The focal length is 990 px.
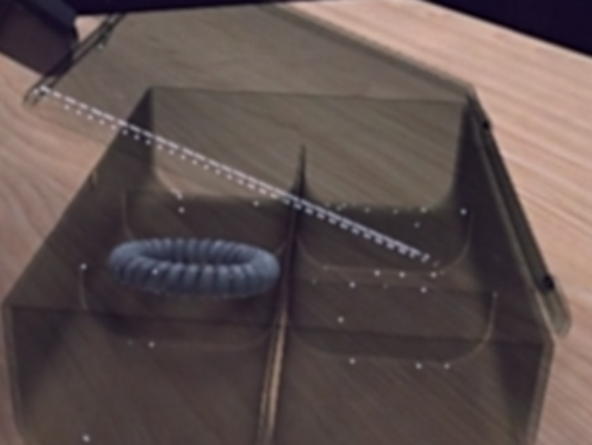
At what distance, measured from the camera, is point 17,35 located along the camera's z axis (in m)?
0.276

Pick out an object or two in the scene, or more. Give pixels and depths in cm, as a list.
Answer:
- clear plastic compartment organizer [325, 171]: 22.5 cm

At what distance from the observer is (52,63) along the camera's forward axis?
0.281 metres

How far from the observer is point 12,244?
0.353 m

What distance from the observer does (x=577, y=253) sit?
0.369m

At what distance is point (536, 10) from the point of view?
1.613m

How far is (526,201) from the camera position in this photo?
41.3 cm
